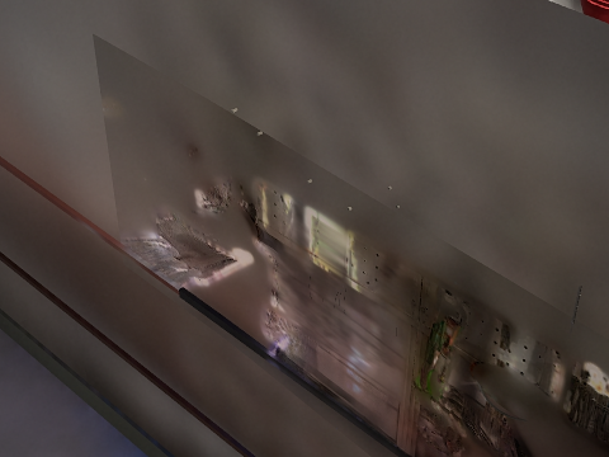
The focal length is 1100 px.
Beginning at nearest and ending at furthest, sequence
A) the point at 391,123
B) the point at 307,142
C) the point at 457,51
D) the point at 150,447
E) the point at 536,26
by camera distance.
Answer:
1. the point at 536,26
2. the point at 457,51
3. the point at 391,123
4. the point at 307,142
5. the point at 150,447

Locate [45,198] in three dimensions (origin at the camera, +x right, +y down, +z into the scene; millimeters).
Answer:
(-704, -81, 2985)

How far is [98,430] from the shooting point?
337.9cm

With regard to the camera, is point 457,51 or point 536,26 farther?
point 457,51

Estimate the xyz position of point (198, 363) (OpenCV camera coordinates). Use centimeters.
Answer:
(-26.9, 34.3, 279.5)

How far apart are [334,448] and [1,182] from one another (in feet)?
4.263

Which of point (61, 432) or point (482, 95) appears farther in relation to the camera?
point (61, 432)

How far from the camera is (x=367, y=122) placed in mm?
1877

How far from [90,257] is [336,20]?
1367mm

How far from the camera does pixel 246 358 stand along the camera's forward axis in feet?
8.522

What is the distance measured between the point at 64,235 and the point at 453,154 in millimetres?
1545

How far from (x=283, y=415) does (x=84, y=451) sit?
97.6 cm

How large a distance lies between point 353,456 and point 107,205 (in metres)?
0.872

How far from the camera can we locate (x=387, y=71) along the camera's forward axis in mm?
1781

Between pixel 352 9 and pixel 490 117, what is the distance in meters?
0.296

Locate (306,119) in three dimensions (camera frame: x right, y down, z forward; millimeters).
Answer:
(3, -196, 1998)

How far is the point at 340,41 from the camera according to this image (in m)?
1.830

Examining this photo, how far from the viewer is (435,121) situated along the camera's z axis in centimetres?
175.4

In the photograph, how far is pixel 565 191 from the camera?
1624 mm

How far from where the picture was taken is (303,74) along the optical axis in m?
1.942

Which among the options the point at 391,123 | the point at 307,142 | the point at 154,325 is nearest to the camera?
the point at 391,123

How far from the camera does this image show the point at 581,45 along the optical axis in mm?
1481
